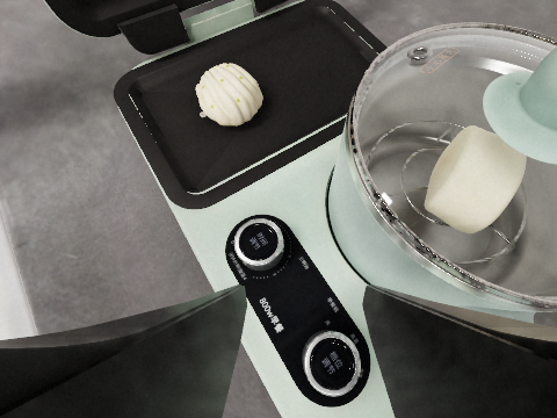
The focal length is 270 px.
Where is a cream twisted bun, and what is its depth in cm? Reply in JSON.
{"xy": [229, 88], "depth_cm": 21.9}
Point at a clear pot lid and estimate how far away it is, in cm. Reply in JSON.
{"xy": [515, 206], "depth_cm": 10.3}
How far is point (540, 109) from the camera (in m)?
0.103
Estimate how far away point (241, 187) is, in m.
0.213
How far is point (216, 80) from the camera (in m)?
0.222
